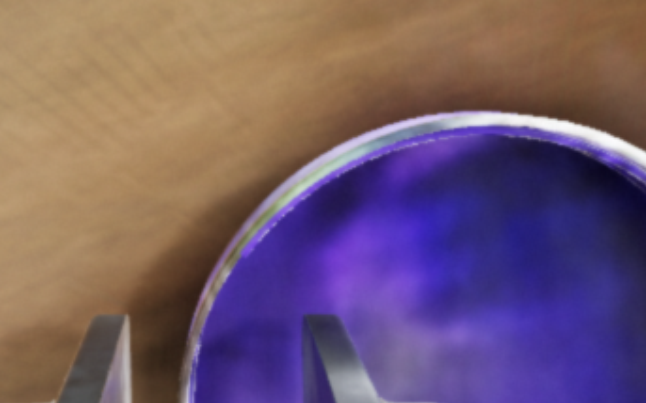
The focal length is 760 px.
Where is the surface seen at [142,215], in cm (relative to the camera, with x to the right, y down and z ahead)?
(-3.3, 0.3, 13.4)

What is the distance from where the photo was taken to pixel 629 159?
0.133 meters

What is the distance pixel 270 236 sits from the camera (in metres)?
0.135

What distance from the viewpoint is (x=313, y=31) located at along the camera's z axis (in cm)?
13.1

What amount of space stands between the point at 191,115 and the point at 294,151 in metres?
0.019

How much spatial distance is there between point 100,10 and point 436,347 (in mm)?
85

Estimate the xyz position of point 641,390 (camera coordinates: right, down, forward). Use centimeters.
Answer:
(5.8, 3.4, 15.2)

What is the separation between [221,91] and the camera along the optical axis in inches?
5.18

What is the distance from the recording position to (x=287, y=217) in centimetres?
13.5

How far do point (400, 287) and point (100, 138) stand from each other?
6.0 cm

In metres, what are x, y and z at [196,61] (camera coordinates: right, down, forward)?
(-0.022, -0.024, 0.130)

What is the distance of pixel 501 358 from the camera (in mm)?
147

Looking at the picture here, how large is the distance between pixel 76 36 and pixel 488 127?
0.231 feet

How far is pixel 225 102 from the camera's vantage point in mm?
132

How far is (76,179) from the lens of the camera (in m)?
0.131

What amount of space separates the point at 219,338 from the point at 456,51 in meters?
0.066

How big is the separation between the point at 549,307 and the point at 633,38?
0.162 feet

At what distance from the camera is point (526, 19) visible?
136mm
